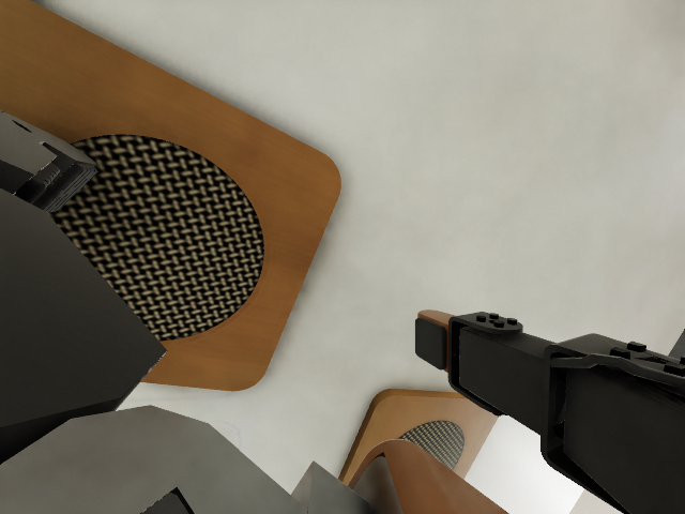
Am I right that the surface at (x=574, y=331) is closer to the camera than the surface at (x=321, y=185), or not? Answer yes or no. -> No
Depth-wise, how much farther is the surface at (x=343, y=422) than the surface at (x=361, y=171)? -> Approx. 56 millimetres
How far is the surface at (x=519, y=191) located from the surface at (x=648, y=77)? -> Approx. 133 millimetres
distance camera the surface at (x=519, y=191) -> Approx. 189 millimetres
